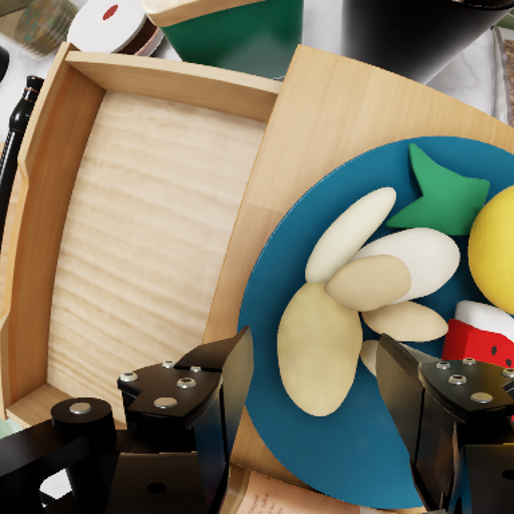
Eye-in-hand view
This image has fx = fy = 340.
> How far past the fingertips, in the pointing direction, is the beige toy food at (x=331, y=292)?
0.8 centimeters
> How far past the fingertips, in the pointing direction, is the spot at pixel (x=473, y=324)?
1.6 centimeters
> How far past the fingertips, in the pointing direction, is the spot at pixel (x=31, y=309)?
10.4 centimeters
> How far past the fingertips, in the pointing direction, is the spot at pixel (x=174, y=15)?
0.9 centimeters
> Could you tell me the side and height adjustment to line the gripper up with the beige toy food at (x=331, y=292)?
0.8 centimeters to the right, 2.8 centimeters up
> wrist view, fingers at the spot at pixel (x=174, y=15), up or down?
up
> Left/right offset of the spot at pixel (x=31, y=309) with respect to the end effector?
28.0 centimeters to the left
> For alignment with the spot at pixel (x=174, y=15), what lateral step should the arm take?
8.8 centimeters to the left
